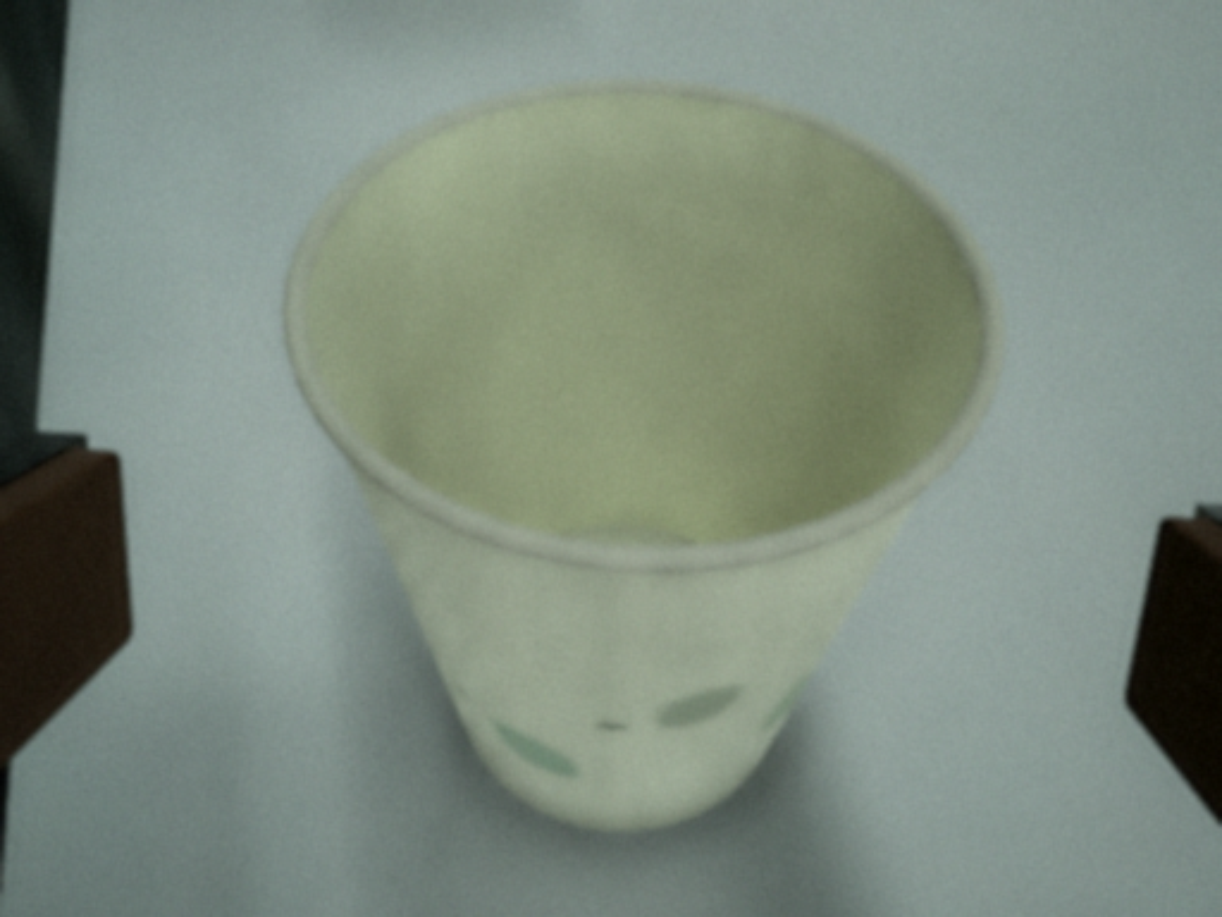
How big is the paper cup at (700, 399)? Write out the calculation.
Physical span ≈ 7.0 cm
Opposite edges: (389, 552), (985, 260)
Apparent span = √((985 - 389)² + (552 - 260)²) = 664 px
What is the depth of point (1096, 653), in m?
0.188
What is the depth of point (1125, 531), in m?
0.205
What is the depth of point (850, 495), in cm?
15.4
